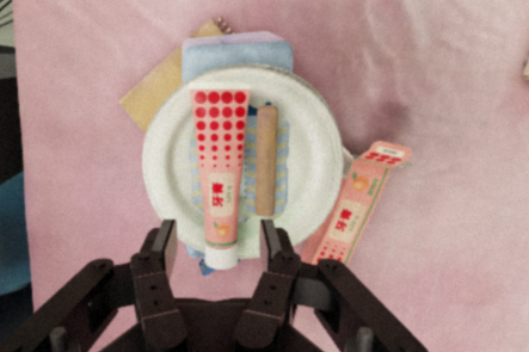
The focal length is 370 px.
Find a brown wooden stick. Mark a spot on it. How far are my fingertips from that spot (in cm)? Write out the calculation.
Where the fingertips would meet: at (217, 238), depth ≈ 20.7 cm
Brown wooden stick: at (263, 112), depth ≈ 31.4 cm
Ahead = object depth - fingertip depth = 31.4 - 20.7 = 10.7 cm
Right of the fingertips ≈ 3.6 cm
Down from the fingertips ≈ -8.2 cm
Total distance = √(ahead² + right² + down²) = √(10.7² + 3.6² + (-8.2)²) = 14.0 cm
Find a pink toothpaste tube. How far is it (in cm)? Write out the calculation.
Pixel: (208, 100)
Edge pixels: (219, 82), (219, 247)
Apparent size = 247 - 82 = 165 px
Physical size ≈ 14.1 cm
Depth = focal length × physical size / apparent size = 370 × 14.1 / 165 = 31.6 cm
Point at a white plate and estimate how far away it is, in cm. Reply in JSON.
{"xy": [309, 208], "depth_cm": 34.3}
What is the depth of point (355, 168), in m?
0.418
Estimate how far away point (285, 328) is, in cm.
12.5
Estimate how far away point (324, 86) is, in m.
0.425
